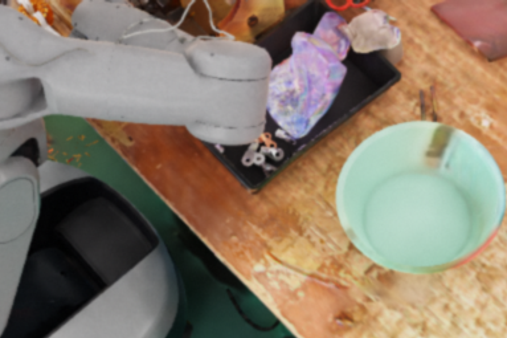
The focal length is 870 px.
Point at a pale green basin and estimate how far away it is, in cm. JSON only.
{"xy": [441, 184], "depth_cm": 152.6}
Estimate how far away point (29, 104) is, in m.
1.064
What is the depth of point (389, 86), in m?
1.554
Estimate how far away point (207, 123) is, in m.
1.044
